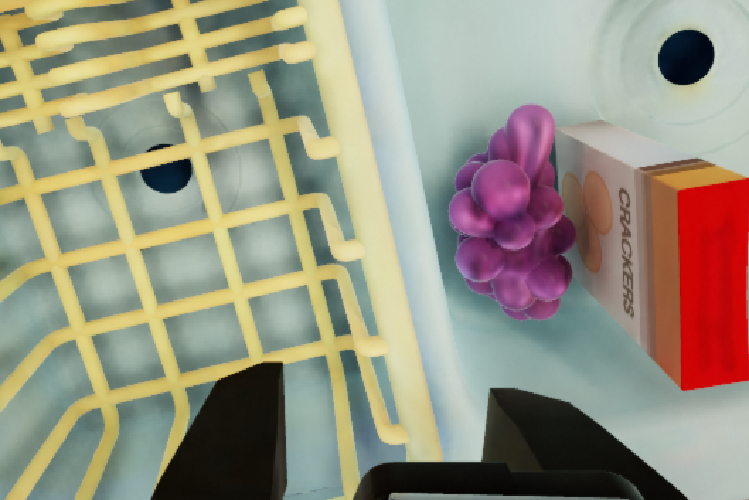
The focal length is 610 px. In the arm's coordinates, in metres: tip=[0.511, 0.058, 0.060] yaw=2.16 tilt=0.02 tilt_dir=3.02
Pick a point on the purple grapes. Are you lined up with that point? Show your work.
Purple grapes: at (510, 217)
Going straight down, the gripper lands at: (367, 353)
Offset right in the image: about 0.042 m
Offset up in the image: about 0.025 m
Image right, in the arm's axes = (cos(yaw), sin(yaw)) = (cos(2.16), sin(2.16)) = (-0.556, 0.831)
Image up, in the arm's axes = (-sin(yaw), cos(yaw)) = (-0.831, -0.556)
Move = offset right * image right + offset up * image up = 0.042 * (-0.556, 0.831) + 0.025 * (-0.831, -0.556) = (-0.044, 0.021) m
Goal = tip + move = (0.511, 0.058) + (-0.044, 0.021) = (0.467, 0.079) m
Length of the move = sqrt((-0.044)^2 + 0.021^2) = 0.049 m
Lined up (within 0.02 m)? 0.049 >= 0.02, so no
